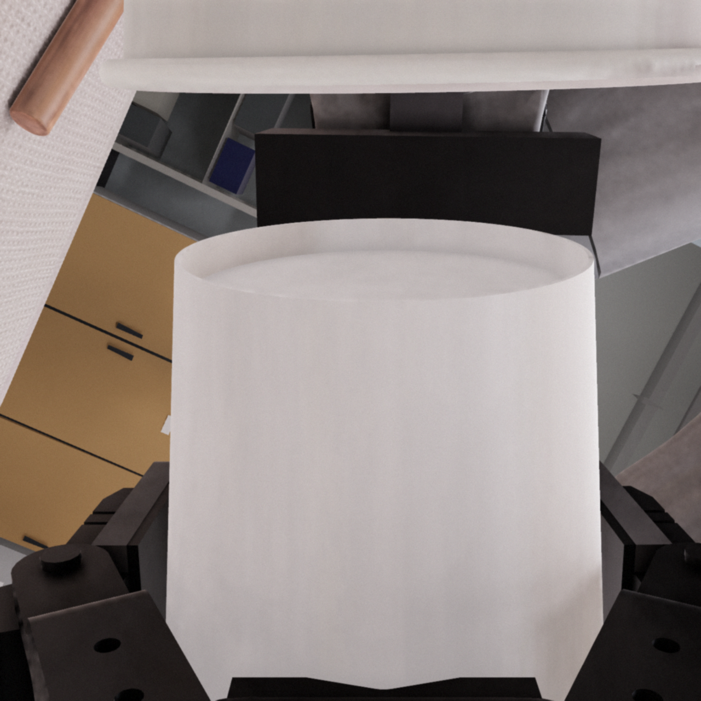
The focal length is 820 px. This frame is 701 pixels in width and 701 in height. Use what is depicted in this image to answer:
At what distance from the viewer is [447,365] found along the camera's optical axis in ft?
0.267

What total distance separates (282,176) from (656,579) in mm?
152

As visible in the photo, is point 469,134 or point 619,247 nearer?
point 469,134

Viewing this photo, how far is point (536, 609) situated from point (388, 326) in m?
0.038

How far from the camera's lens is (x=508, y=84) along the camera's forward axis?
0.066m

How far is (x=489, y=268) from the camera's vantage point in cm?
11.6

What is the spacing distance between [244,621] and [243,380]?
0.028 meters

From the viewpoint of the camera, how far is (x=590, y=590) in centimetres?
10.1

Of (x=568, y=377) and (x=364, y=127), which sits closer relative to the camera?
(x=568, y=377)

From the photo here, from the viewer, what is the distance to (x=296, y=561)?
8.8 centimetres

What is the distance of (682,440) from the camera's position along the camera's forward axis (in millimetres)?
403

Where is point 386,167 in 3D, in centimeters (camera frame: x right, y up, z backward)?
(0.9, 4.8, -21.6)

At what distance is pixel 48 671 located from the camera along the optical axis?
74 millimetres

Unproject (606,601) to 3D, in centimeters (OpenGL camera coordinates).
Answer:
(3.7, -3.6, -11.8)

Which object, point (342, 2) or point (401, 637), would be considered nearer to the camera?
point (342, 2)

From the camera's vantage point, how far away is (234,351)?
0.086m

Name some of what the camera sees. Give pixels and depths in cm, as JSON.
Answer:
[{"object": "brown wooden rolling pin", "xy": [92, 17], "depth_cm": 53.1}]

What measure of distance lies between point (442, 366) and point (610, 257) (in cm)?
24.5
